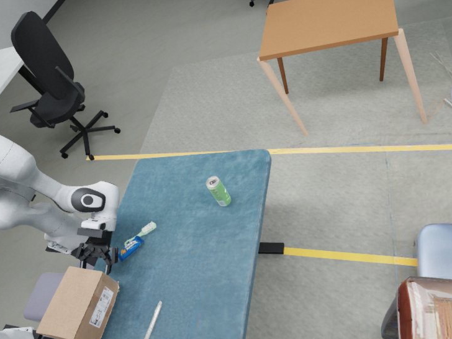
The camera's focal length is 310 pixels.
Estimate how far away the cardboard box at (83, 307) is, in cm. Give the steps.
Actual size ≈ 20.2 cm
Edge pixels: (53, 296), (108, 317)
Size in pixels = √((108 − 53)² + (317 − 296)²) = 59 px
Distance from the camera = focal length × actual size / size in pixels = 310 × 20.2 / 59 = 106.1 cm
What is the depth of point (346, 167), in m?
2.14
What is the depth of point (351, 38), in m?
1.69
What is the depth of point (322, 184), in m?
2.12
